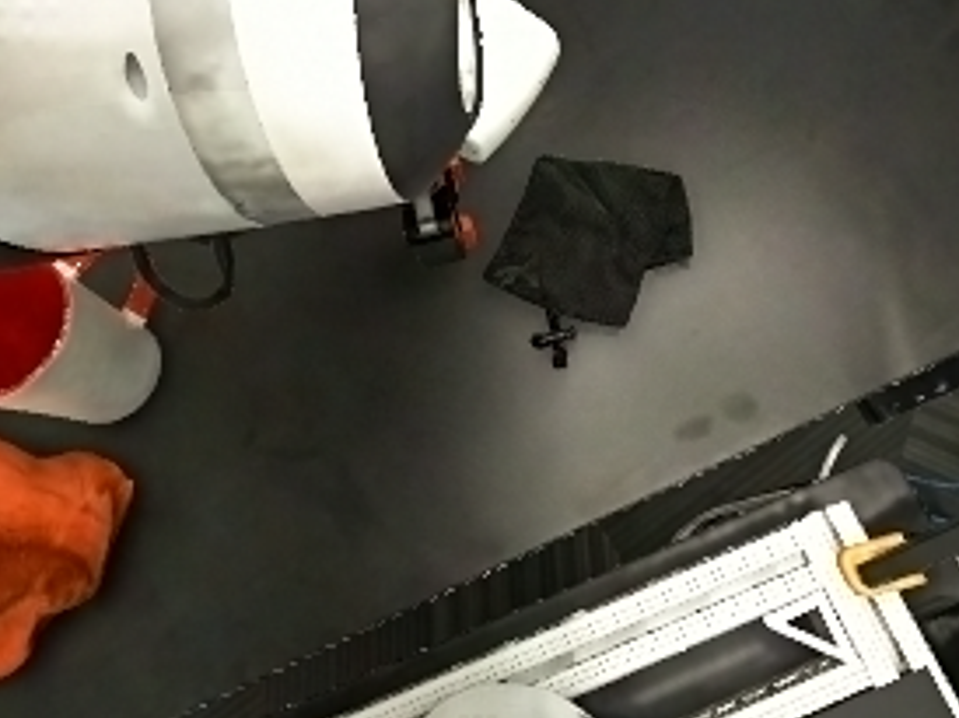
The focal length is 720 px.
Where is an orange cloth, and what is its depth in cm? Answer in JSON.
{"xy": [1, 555], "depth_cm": 45.0}
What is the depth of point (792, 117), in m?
0.522
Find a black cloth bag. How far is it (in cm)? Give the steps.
Pixel: (565, 257)
Opposite edges: (525, 300), (650, 168)
Size in the image = √((650 - 525)² + (300 - 168)²) = 182 px
Actual size ≈ 13.2 cm
Distance from the camera = focal length · actual size / size in the image = 720 · 13.2 / 182 = 52.2 cm
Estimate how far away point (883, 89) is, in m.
0.523
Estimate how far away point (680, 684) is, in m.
0.441
